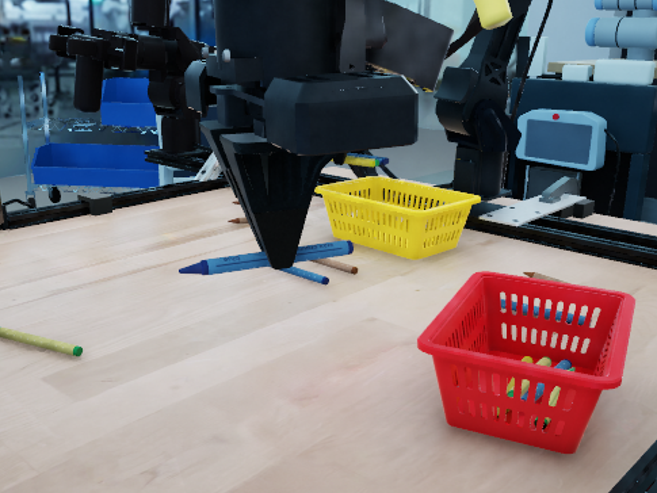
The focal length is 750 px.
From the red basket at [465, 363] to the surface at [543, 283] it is 146 mm.
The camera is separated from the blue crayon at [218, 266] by 362 mm.
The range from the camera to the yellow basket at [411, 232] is 780 mm.
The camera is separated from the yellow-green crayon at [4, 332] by 569 mm.
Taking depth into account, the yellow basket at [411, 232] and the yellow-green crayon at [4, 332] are 405 mm apart.
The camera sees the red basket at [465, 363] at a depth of 444 mm.
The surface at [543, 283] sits 559 mm from the camera.
